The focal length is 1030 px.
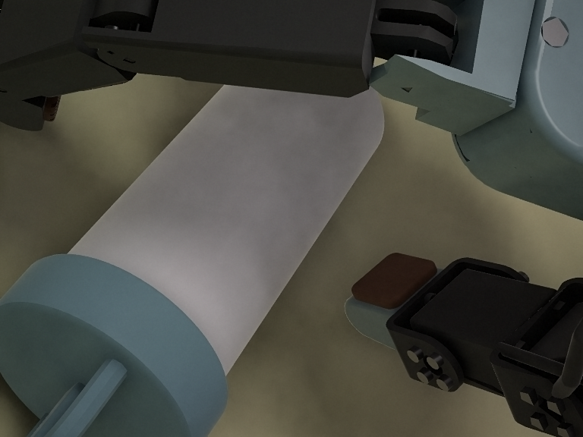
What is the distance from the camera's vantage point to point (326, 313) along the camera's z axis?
298 millimetres

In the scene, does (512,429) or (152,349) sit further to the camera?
(512,429)

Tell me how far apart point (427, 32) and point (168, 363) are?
8.5 cm

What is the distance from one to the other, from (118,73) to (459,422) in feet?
0.534

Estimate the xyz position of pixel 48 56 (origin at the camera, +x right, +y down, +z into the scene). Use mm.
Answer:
(-46, -31, 196)

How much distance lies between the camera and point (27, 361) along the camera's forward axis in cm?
22.6

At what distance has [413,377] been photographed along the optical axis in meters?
0.264

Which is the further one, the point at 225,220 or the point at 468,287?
the point at 468,287

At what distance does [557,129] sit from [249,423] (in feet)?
0.440

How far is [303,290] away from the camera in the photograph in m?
0.297

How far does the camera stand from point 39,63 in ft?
0.657

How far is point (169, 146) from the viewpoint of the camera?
10.12 inches

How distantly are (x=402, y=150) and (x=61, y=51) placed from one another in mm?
166

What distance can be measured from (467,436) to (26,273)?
14.7 cm

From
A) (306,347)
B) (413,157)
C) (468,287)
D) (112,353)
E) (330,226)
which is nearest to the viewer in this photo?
(112,353)

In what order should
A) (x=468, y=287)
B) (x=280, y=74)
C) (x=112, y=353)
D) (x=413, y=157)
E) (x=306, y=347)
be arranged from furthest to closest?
(x=413, y=157) > (x=306, y=347) > (x=468, y=287) > (x=112, y=353) > (x=280, y=74)

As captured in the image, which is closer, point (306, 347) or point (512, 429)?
point (306, 347)

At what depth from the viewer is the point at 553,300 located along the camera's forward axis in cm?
24.0

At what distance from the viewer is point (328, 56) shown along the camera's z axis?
172 mm

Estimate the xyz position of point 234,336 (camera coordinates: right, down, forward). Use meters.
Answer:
(-0.013, 0.027, 0.231)

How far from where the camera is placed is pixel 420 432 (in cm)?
29.7

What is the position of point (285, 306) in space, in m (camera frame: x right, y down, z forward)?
(-0.002, 0.025, 0.292)

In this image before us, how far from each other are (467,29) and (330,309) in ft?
0.449
